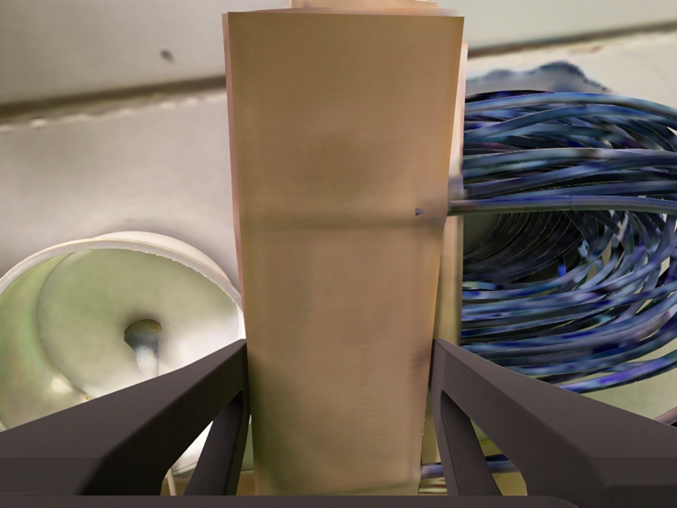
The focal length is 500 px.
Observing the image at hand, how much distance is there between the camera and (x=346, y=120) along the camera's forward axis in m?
0.101

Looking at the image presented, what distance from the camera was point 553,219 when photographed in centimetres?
24.1

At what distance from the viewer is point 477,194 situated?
14.8 centimetres

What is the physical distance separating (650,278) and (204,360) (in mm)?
193

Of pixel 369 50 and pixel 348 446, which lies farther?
pixel 348 446

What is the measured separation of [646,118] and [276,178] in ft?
0.441

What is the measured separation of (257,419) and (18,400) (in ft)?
0.423

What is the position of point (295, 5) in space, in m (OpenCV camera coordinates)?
(-0.012, -0.072, 0.144)

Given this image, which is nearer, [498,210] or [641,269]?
[498,210]

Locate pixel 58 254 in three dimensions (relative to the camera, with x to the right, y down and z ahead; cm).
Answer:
(-9.3, 0.0, 16.6)

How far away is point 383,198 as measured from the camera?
107 millimetres

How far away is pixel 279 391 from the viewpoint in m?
0.122

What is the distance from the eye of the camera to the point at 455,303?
0.526ft

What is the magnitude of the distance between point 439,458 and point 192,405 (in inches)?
5.11

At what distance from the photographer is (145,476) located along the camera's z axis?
0.213 ft

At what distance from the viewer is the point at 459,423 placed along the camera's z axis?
0.375 feet

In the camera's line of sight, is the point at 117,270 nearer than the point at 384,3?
No

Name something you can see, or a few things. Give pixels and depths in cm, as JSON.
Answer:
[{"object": "glue swab", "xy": [144, 350], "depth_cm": 21.4}, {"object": "brown cardboard strip", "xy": [364, 114], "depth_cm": 10.1}]
